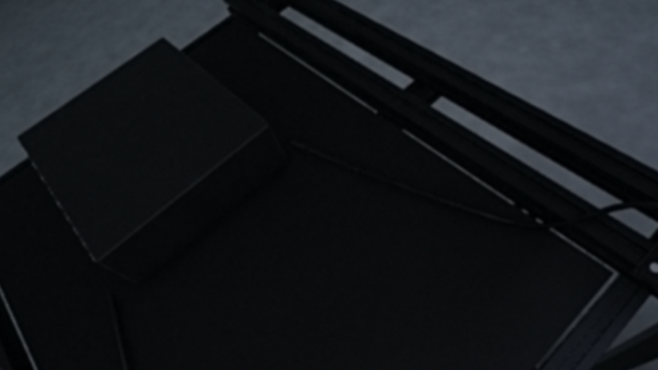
depth reading for the box at pixel (162, 110) (metres) ... 0.506
width across the box at pixel (162, 110) (metres) ... 0.230
